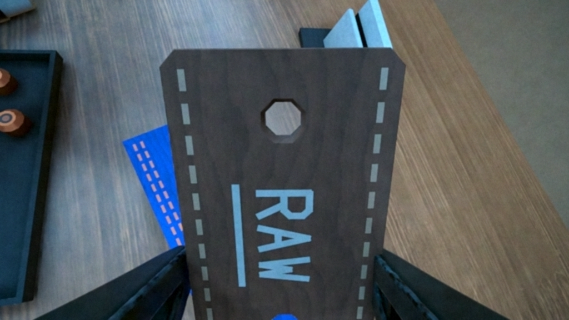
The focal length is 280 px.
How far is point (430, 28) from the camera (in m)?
0.379
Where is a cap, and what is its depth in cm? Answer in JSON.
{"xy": [8, 120], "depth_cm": 22.1}
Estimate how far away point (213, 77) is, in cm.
6.5
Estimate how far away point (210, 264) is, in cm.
8.2
